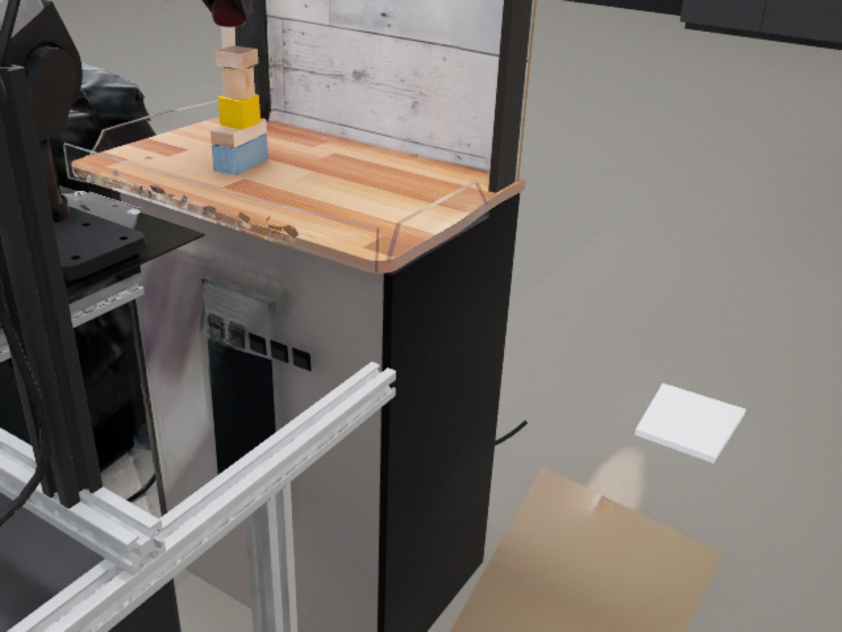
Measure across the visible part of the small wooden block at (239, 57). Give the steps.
Actual size ≈ 4.0 cm
Edges: (215, 57), (257, 57)
Size in the image = 257 - 215 = 42 px
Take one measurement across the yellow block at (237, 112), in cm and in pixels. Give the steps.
Actual size ≈ 3.8 cm
Edges: (220, 112), (259, 112)
Size in the image = 259 - 220 = 39 px
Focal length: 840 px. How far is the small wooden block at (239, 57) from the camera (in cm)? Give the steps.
Depth = focal length × actual size / size in the image = 840 × 4.0 / 42 = 80.0 cm
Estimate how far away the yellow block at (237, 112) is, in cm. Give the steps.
Depth = focal length × actual size / size in the image = 840 × 3.8 / 39 = 81.8 cm
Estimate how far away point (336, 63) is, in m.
0.938
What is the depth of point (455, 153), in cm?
89.7
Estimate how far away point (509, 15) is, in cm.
75.4
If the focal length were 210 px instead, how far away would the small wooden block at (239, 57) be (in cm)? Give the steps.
Depth = focal length × actual size / size in the image = 210 × 4.0 / 42 = 20.0 cm
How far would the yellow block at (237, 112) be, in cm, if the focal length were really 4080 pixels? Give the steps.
Depth = focal length × actual size / size in the image = 4080 × 3.8 / 39 = 397.5 cm
